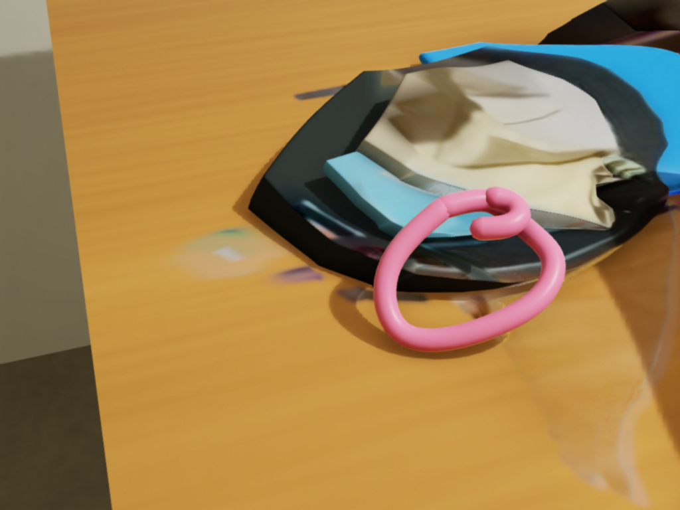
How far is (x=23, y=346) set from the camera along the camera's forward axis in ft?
5.092

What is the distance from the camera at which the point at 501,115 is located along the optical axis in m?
0.596

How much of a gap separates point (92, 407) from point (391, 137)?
42.92 inches

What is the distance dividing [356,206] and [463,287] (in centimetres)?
9.3

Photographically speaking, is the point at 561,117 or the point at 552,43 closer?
the point at 561,117

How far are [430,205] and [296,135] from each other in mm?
153

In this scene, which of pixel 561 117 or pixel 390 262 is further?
pixel 561 117

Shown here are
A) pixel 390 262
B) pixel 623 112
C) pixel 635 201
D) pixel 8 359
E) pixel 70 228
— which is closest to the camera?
pixel 390 262

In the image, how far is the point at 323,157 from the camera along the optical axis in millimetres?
570

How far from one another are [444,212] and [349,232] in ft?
0.239

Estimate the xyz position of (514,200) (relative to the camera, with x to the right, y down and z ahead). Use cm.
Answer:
(9.2, -2.9, 45.2)

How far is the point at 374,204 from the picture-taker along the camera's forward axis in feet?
1.648

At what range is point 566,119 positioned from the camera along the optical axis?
0.594m

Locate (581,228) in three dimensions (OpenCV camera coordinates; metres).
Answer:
(0.145, -0.016, 0.515)

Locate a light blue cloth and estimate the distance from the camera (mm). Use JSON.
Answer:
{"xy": [380, 195], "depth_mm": 510}

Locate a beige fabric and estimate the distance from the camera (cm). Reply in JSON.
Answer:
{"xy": [549, 157], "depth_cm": 56.8}

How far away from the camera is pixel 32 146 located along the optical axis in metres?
1.340

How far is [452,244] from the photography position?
1.659ft

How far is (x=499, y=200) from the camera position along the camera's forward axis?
0.454 metres
